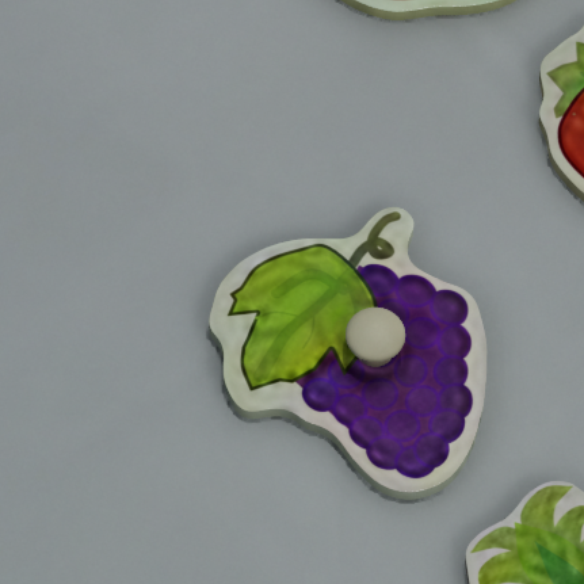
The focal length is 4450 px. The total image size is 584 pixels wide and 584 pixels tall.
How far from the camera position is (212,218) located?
3.267 feet

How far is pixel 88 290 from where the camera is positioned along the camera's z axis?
0.99 metres

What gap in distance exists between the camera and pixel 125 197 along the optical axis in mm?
998

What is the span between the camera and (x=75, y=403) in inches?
38.36

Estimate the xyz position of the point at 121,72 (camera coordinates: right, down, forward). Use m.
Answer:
(-0.039, -0.050, 1.014)

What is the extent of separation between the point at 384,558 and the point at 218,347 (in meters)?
0.06

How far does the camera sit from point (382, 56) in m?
1.01

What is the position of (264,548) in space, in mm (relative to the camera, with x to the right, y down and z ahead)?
(-6, 55, 958)

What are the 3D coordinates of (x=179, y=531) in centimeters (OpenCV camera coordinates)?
(-2.4, 5.2, 96.0)

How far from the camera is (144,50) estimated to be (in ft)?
3.33

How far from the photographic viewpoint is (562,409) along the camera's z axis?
3.192 feet

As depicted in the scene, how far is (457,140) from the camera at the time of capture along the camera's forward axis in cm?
100.5

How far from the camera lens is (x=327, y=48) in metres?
1.02
